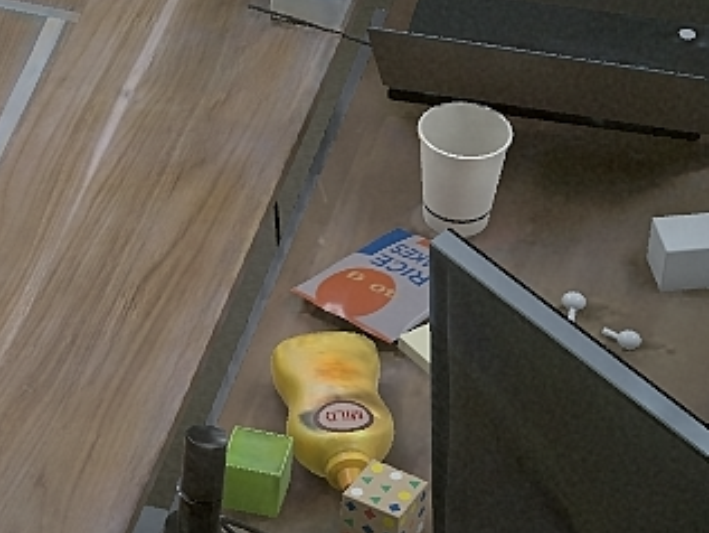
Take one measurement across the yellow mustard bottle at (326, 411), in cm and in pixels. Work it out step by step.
True span ≈ 9.1 cm
Opposite edges: (286, 422), (381, 398)
Apparent span = √((381 − 286)² + (422 − 398)²) = 98 px
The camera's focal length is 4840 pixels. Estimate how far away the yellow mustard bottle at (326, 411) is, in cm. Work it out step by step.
Distance = focal length × true span / apparent span = 4840 × 9.1 / 98 = 449.4 cm
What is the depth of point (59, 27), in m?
4.790
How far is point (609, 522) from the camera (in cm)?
373.6
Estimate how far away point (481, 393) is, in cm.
384.3
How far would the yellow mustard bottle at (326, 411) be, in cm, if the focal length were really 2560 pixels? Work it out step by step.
Distance = focal length × true span / apparent span = 2560 × 9.1 / 98 = 237.7 cm
